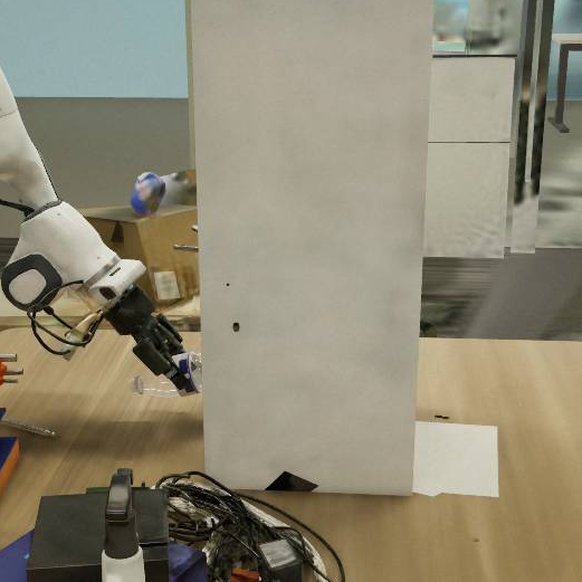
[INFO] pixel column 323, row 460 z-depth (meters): 1.40
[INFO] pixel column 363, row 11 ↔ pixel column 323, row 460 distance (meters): 0.61
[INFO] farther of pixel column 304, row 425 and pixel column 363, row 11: pixel column 304, row 425
